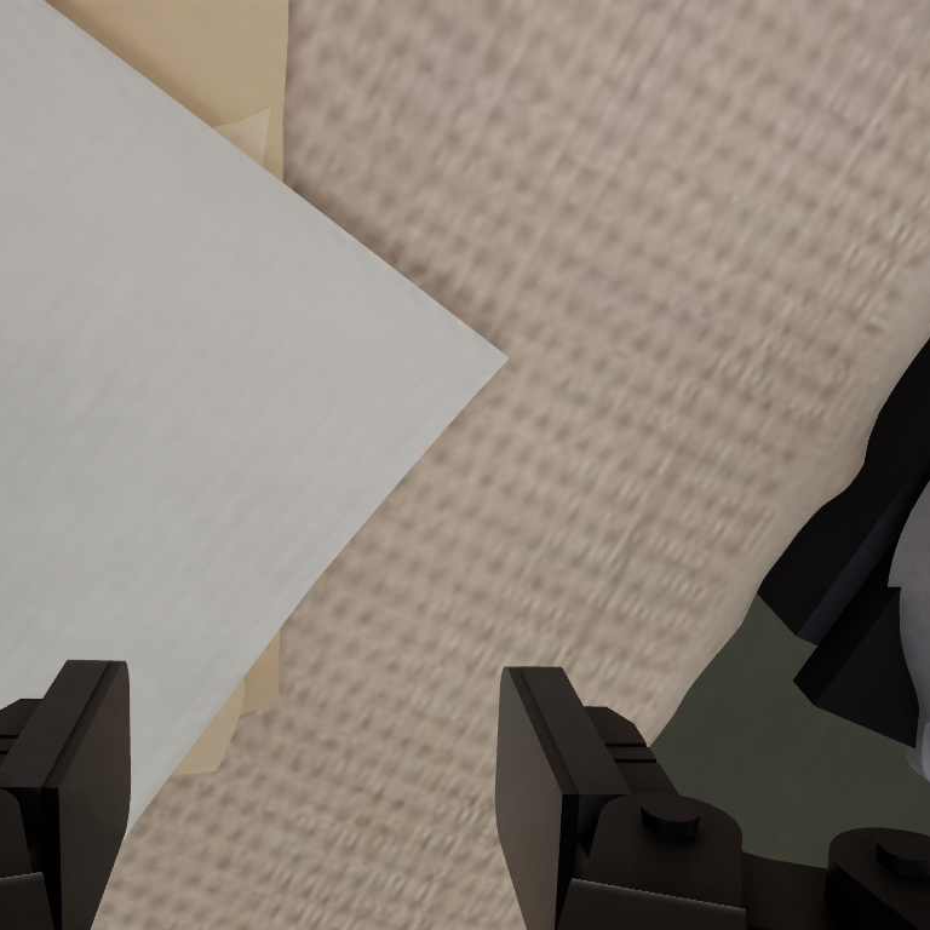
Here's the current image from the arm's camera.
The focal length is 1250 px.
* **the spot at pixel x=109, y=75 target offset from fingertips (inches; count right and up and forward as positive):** (-2.1, 3.8, 7.4)
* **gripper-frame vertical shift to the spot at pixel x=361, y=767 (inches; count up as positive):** -4.6
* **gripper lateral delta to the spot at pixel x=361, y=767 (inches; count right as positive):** 0.5
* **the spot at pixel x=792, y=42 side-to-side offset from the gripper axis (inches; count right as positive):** 5.1
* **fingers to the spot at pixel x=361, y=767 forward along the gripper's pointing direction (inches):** 9.8
